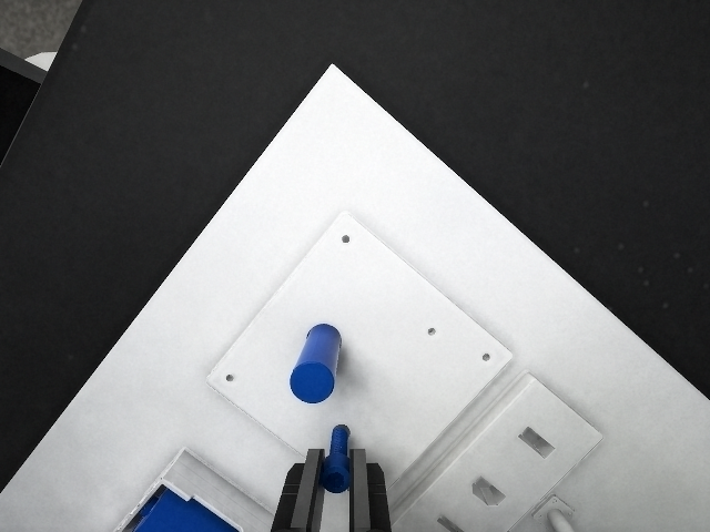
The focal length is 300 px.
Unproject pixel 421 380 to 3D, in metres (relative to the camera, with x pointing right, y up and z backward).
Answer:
(0.033, -0.057, -0.152)

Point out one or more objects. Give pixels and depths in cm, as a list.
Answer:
- blue peg [322, 348]: 12.1 cm
- small blue screw [338, 458]: 12.9 cm

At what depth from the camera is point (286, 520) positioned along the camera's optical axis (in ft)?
0.33

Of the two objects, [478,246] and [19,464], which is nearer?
[478,246]

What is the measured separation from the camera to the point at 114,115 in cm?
15.1

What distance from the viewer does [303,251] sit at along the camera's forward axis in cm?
15.3

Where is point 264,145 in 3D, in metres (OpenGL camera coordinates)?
(-0.045, 0.060, -0.152)

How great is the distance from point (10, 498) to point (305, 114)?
10.42 inches

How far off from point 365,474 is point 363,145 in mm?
140

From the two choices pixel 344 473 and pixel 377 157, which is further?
pixel 377 157

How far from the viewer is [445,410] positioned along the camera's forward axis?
0.15 m

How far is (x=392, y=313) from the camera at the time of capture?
0.15 m

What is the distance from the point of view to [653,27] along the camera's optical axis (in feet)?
0.47

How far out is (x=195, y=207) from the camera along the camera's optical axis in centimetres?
15.6

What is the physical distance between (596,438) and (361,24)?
236 mm

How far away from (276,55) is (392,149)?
72 millimetres

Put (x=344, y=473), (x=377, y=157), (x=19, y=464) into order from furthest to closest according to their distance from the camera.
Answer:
1. (x=19, y=464)
2. (x=377, y=157)
3. (x=344, y=473)

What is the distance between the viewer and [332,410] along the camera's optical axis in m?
0.15
